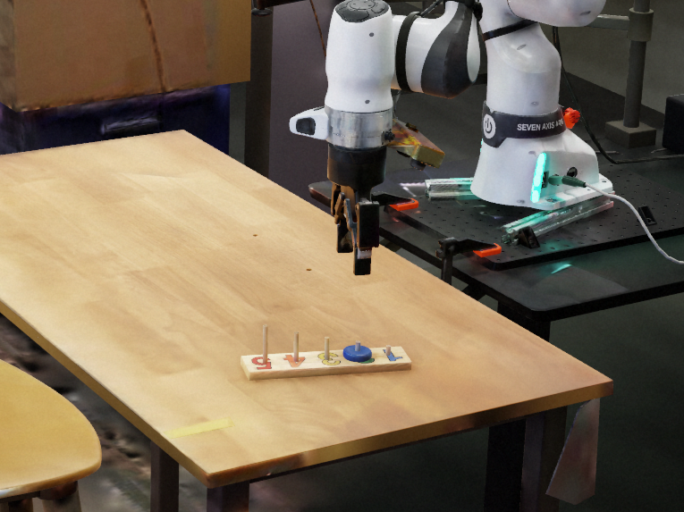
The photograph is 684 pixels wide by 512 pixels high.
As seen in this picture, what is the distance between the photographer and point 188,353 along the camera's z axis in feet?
9.397

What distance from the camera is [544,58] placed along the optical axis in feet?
10.715

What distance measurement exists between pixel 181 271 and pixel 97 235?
19.3 cm

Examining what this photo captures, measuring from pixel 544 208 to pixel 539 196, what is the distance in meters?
0.022

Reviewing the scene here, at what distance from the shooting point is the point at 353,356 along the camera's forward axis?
2.824 m

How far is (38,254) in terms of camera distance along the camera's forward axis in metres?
3.185

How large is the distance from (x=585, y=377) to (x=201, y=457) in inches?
21.97

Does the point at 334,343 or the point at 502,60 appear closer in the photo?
the point at 334,343

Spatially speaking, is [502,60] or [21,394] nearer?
[21,394]

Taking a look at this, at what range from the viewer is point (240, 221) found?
335.3 centimetres

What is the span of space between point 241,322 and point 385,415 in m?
0.346

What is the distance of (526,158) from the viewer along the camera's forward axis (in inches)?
129.84

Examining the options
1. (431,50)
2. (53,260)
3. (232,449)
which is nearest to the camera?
(232,449)

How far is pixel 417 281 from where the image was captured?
10.304 ft

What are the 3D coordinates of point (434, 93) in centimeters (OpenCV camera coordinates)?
(12.0, -21.0, 281.5)

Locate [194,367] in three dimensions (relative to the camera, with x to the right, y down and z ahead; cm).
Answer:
(-19.1, 14.5, 282.1)

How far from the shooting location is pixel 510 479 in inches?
137.93
